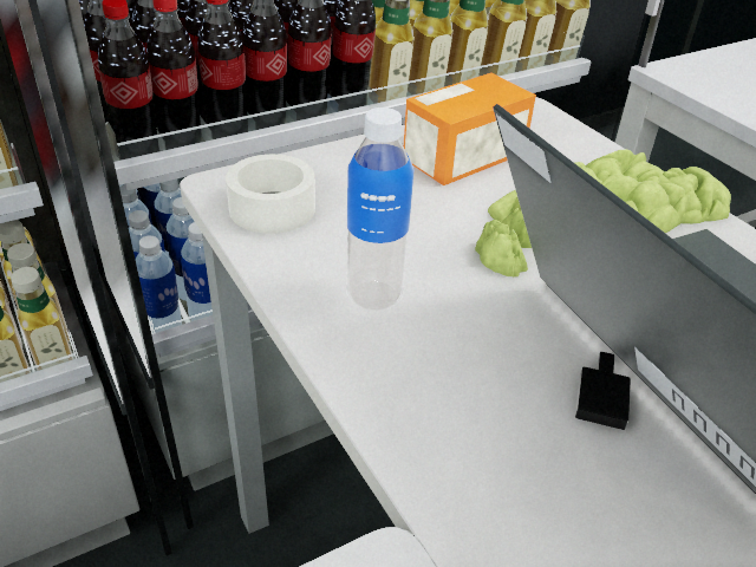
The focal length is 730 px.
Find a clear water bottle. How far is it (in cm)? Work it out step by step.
Location: (375, 254)
Edge pixels: (347, 208), (410, 209)
Span in pixels = √((410 - 347)² + (209 - 208)²) = 63 px
Actual span ≈ 6.0 cm
Distance from the camera = focal length × actual span / span in pixels = 730 × 6.0 / 63 = 69.5 cm
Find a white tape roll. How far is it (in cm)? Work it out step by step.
Location: (262, 217)
Edge pixels: (226, 194), (315, 194)
Span in pixels = 315 - 226 = 89 px
Actual span ≈ 10.3 cm
Distance from the camera = focal length × actual span / span in pixels = 730 × 10.3 / 89 = 84.5 cm
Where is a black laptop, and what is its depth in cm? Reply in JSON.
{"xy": [592, 264], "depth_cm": 61.8}
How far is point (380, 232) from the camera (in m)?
0.68
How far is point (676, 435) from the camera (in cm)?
64.4
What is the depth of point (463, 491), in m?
0.59
